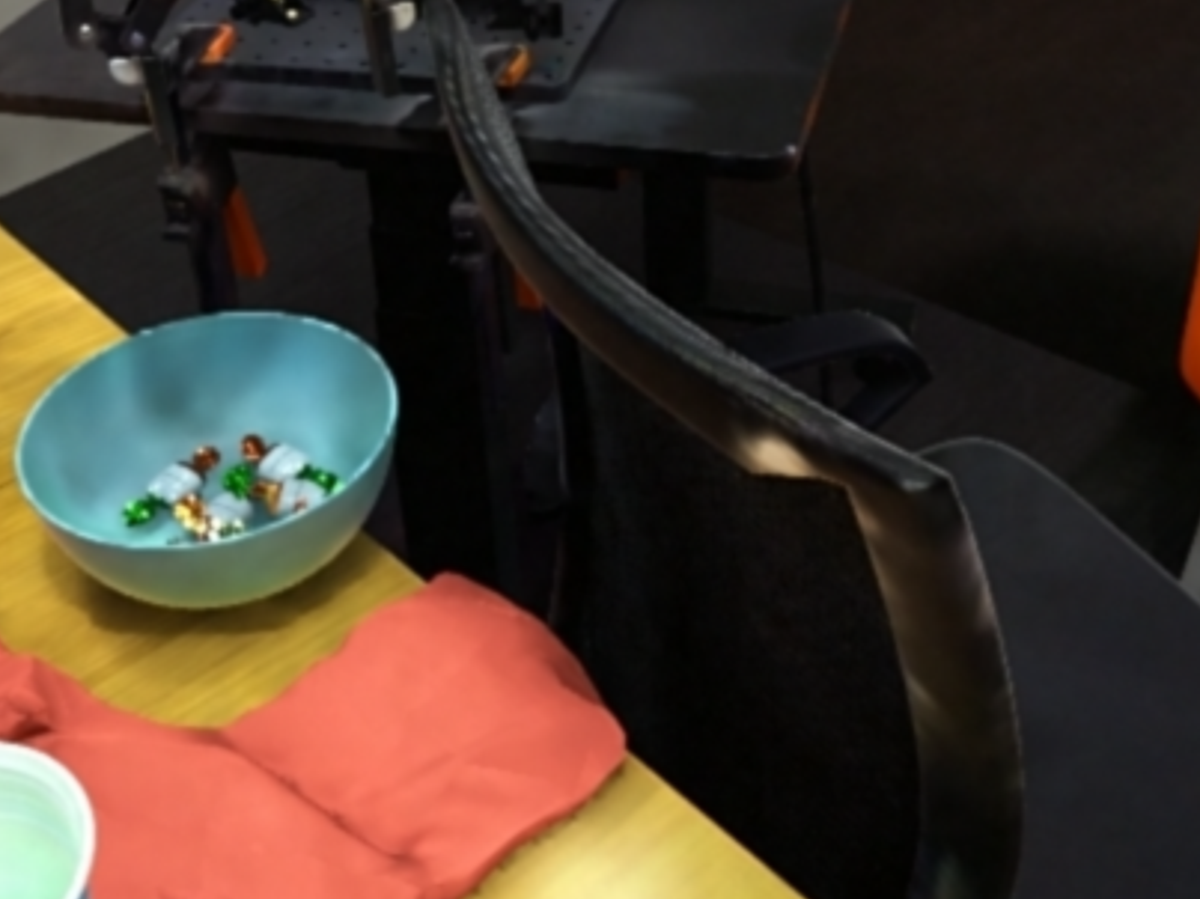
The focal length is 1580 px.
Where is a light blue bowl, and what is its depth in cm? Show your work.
Pixel: (102, 436)
Endpoints: (15, 459), (390, 459)
Span in the image = 390 - 15 = 375 px
Real span ≈ 17.1 cm
Depth = focal length × real span / span in the image = 1580 × 17.1 / 375 = 72.0 cm
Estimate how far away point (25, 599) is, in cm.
72.2
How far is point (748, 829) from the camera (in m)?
0.816
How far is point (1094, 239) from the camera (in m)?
2.275
